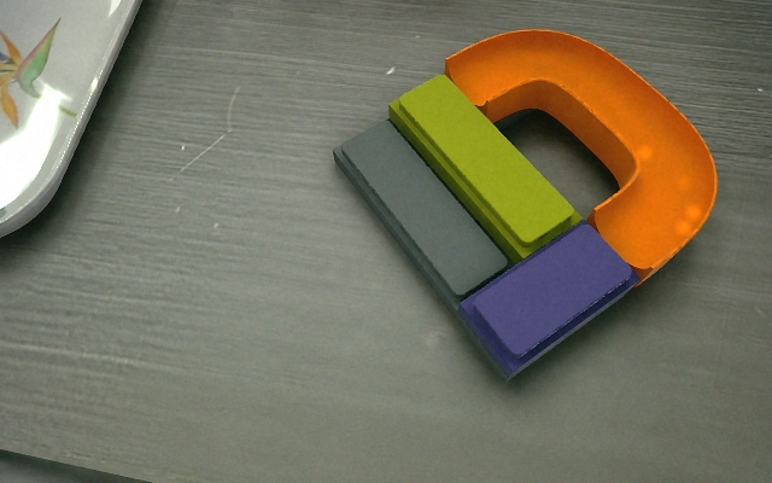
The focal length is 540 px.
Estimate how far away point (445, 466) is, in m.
0.201
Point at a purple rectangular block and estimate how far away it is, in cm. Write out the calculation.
Pixel: (543, 278)
Edges: (481, 342), (611, 247)
Size in pixels = sqrt((611 - 481)^2 + (342 - 247)^2) = 161 px
Physical size: about 6.3 cm
Distance from the camera = focal length * physical size / size in pixels = 540 * 6.3 / 161 = 21.1 cm
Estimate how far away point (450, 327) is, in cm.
22.4
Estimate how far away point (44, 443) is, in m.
0.210
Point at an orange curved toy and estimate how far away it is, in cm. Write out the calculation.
Pixel: (642, 210)
Edges: (508, 32), (692, 238)
Size in pixels = sqrt((692 - 508)^2 + (238 - 32)^2) = 276 px
Physical size: about 12.4 cm
Distance from the camera = focal length * physical size / size in pixels = 540 * 12.4 / 276 = 24.3 cm
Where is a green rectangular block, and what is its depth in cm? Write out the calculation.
Pixel: (486, 155)
Edges: (416, 87), (549, 242)
Size in pixels = sqrt((549 - 416)^2 + (242 - 87)^2) = 204 px
Physical size: about 9.3 cm
Distance from the camera = focal length * physical size / size in pixels = 540 * 9.3 / 204 = 24.6 cm
